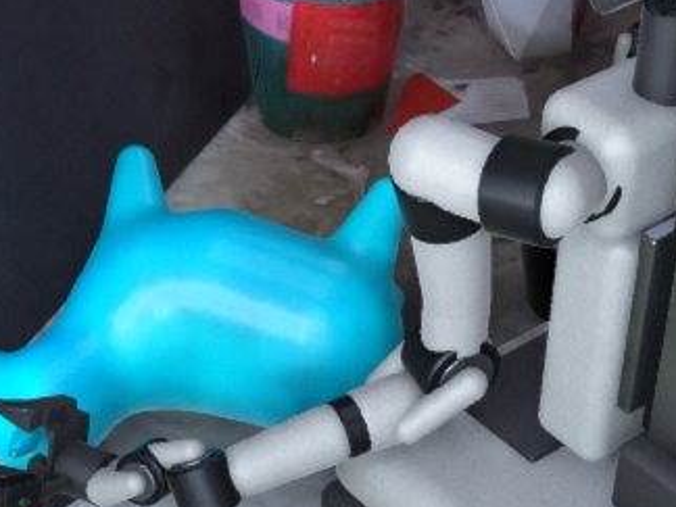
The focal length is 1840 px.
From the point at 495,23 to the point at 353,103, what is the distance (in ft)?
1.241

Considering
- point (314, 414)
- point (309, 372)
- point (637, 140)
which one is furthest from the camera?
point (309, 372)

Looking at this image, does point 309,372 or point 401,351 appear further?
point 309,372

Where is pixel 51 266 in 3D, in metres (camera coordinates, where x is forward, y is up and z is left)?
(2.439, -0.017, 0.374)

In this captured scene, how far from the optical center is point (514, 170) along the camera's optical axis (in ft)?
5.404

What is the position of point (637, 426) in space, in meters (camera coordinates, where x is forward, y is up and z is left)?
(1.914, -0.181, -0.314)

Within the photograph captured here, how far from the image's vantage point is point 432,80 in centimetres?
294.9

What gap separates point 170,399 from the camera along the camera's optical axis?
220.6 cm

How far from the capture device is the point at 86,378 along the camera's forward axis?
83.08 inches

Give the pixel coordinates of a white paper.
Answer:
(508, 97)

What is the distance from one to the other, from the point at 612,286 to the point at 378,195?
1.737 feet

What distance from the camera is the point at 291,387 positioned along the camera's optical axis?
213.2 cm

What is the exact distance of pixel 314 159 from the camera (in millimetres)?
2758

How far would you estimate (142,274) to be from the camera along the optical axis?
2.141 m

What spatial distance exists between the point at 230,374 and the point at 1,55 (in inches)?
19.79

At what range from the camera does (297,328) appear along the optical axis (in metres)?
2.108

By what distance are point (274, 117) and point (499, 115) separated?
1.169 feet
